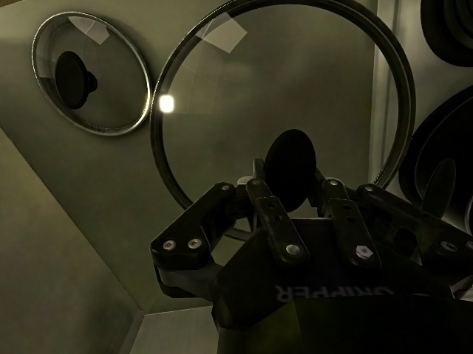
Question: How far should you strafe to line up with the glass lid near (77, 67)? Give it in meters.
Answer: Left 0.218 m.

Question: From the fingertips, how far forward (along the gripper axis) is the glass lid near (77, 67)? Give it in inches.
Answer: 4.3 in.

